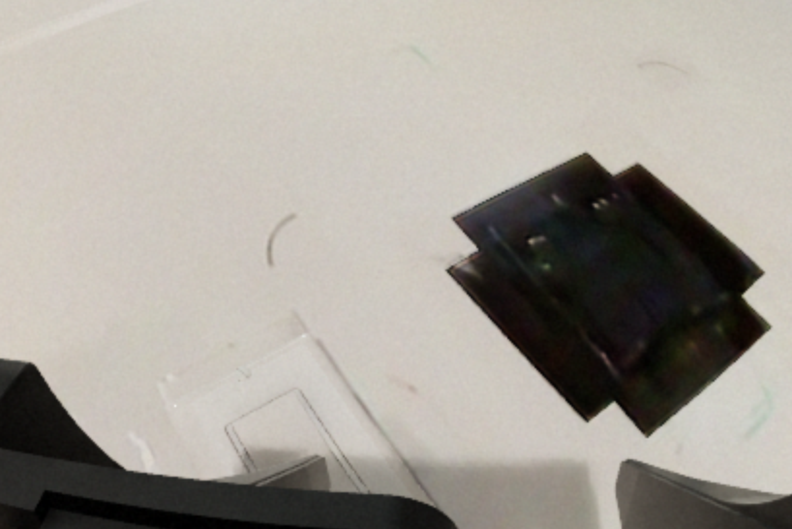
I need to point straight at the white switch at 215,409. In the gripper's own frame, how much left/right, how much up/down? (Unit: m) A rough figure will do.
0.10 metres left; 0.04 metres down
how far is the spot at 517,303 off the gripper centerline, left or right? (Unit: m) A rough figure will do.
0.02 metres right
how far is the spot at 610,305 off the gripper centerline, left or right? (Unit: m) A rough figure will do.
0.07 metres right
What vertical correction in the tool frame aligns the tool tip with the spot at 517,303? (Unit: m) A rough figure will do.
0.06 metres down
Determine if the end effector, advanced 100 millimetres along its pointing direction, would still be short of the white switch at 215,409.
nope
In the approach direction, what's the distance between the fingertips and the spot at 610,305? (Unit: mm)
154 millimetres
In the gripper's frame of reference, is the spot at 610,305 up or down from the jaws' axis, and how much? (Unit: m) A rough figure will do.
0.06 metres down
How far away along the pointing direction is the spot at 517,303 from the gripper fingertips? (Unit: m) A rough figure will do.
0.15 metres
